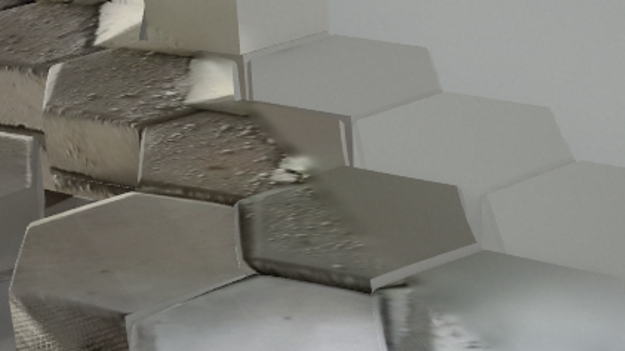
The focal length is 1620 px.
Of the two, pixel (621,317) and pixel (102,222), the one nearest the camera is pixel (621,317).
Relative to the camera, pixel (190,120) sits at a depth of 5 ft.
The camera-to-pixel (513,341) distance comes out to 4 ft.
